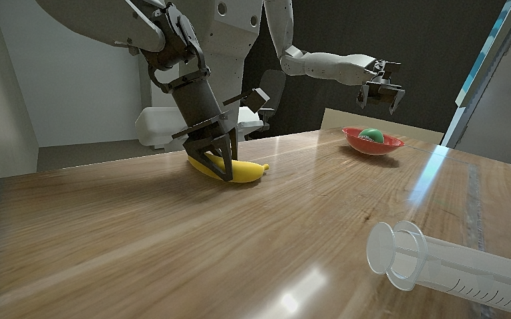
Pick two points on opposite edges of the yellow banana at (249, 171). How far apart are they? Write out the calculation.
True span ≈ 3.4 cm
Edge pixels: (248, 181), (250, 162)
Apparent span = √((250 − 248)² + (181 − 162)²) = 19 px
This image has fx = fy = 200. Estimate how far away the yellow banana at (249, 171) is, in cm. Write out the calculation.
Depth = focal length × true span / apparent span = 200 × 3.4 / 19 = 35.8 cm
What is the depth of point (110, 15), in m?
0.244
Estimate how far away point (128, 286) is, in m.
0.170
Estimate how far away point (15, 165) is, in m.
1.242
